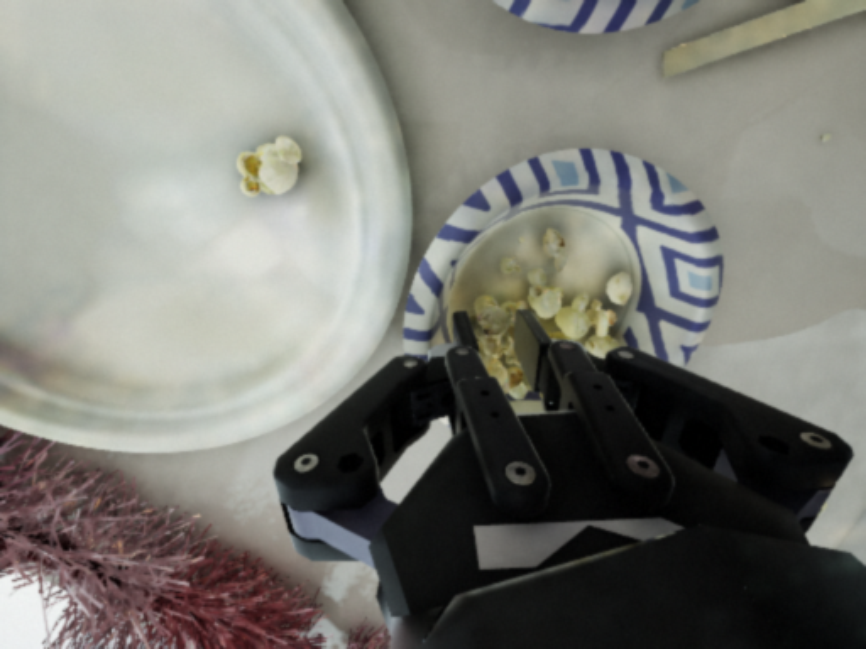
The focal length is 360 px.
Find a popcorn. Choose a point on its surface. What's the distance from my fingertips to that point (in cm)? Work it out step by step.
Where the fingertips would meet: pixel (491, 328), depth ≈ 17.2 cm
Popcorn: pixel (269, 178), depth ≈ 14.1 cm
Forward = object depth - fingertip depth = 14.1 - 17.2 = -3.1 cm
Right of the fingertips ≈ -9.0 cm
Down from the fingertips ≈ -5.8 cm
Distance = sqrt(forward^2 + right^2 + down^2) = sqrt((-3.1)^2 + (-9.0)^2 + (-5.8)^2) = 11.1 cm
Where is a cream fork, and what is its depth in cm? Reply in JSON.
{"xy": [800, 17], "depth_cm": 15.2}
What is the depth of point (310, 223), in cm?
16.2
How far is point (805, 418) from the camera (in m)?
0.283
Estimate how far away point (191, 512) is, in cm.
22.0
